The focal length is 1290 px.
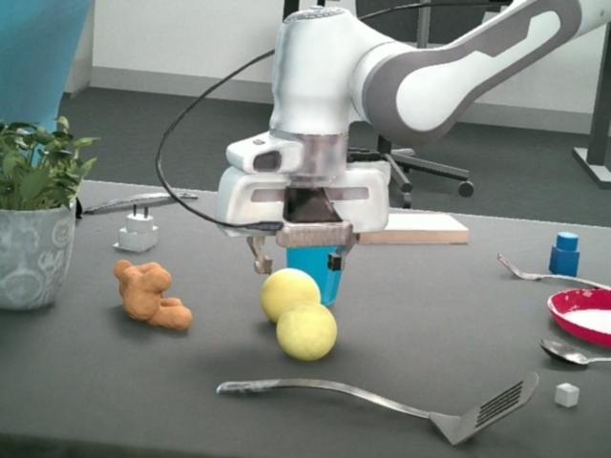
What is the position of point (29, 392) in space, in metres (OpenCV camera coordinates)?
(-0.267, 0.158, 1.249)

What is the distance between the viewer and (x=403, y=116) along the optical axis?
4.334 ft

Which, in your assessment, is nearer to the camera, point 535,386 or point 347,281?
point 535,386

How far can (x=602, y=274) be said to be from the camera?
1833 millimetres

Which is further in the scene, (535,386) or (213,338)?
(213,338)

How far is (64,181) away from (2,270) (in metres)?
0.123

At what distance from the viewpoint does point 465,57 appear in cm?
133.6

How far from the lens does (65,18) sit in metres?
2.269

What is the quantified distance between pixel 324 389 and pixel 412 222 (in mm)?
649

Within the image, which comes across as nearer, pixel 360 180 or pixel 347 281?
pixel 360 180

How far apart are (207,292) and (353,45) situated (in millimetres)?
380

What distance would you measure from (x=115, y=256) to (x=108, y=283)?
0.118 m

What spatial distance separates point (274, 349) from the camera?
4.669 feet

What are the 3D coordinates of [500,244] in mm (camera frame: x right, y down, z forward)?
(293, 24, 1937)

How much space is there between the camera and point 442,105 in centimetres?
132.7

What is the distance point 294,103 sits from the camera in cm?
139.0

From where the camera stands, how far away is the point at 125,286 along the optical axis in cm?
146.7
